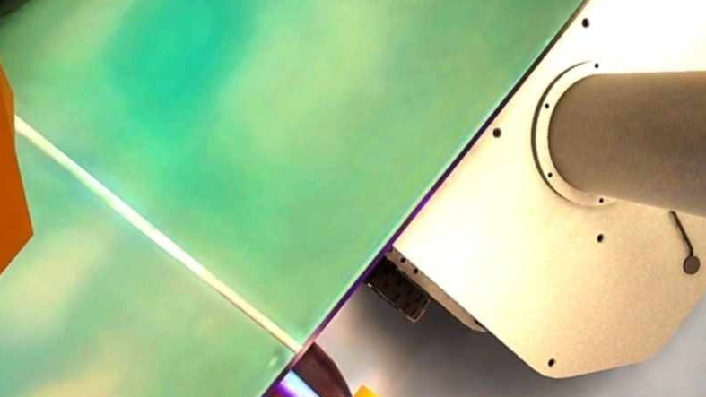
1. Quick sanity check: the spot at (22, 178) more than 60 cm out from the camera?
no
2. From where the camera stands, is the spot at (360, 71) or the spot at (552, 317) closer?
the spot at (360, 71)
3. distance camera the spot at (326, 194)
35.4 cm
